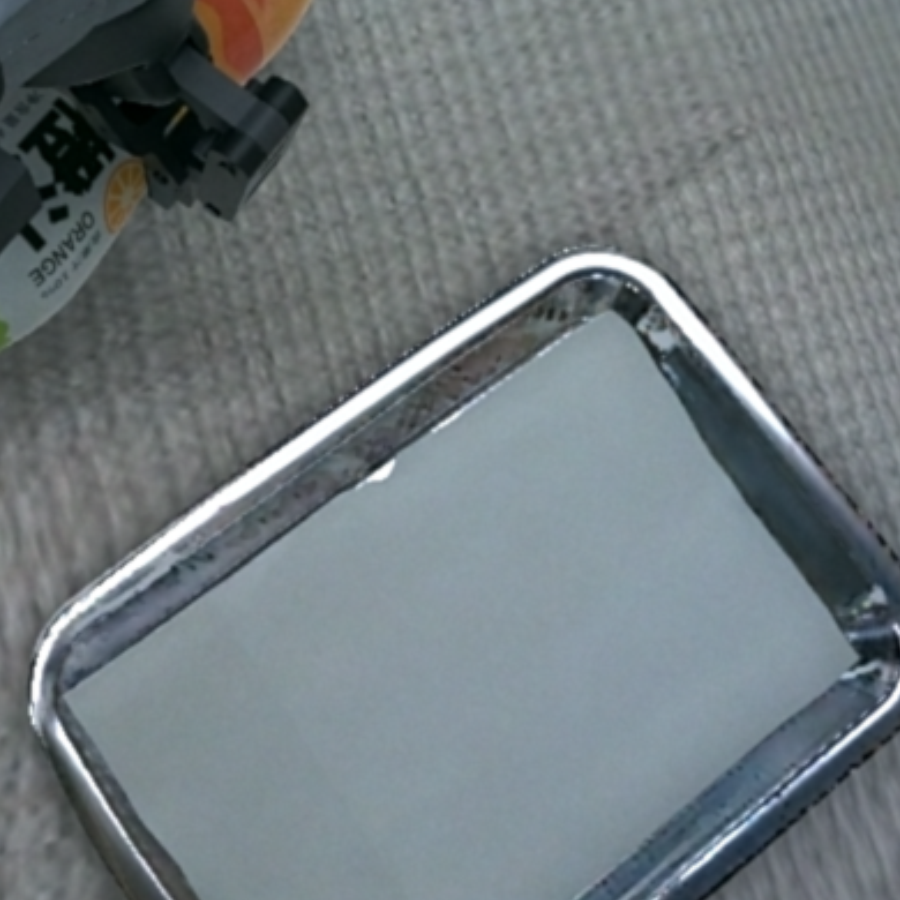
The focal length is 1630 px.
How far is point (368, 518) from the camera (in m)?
0.53
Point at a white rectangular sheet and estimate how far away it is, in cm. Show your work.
Pixel: (561, 541)
Endpoints: (193, 888), (738, 493)
Size in the image = √((738 − 193)² + (888 − 493)²) = 673 px
Physical size ≈ 21.5 cm
Depth = focal length × physical size ÷ size in the image = 1630 × 21.5 ÷ 673 = 52.1 cm
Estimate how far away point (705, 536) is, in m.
0.54
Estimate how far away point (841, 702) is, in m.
0.53
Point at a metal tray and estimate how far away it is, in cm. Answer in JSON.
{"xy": [458, 370], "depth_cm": 53.8}
